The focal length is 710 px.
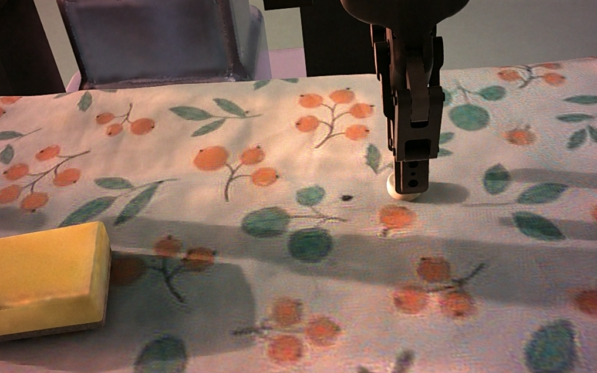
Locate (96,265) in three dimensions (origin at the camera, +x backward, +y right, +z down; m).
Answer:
(-0.432, -0.123, 0.049)

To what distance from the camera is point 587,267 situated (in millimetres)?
431

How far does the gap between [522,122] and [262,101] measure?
0.21 m

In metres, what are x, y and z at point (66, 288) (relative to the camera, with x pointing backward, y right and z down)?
(-0.418, -0.137, 0.060)

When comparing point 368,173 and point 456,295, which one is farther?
point 368,173

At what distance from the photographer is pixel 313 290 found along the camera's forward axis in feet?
1.44

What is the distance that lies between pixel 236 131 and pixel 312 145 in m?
0.07

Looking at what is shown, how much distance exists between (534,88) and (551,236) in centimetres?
17.4

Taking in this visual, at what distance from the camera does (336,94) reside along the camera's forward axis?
0.60m

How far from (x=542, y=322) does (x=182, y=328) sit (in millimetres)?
210

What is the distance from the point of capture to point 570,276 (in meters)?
0.43

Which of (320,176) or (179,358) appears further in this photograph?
(320,176)

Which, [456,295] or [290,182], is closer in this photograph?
[456,295]

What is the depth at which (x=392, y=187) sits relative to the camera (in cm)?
49.1

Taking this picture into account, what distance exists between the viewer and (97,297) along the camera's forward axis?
0.42m

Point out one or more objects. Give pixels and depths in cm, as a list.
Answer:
- yellow sponge (57, 277): 42.6 cm

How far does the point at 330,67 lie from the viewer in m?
0.84

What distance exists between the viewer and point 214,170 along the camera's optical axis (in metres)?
0.54
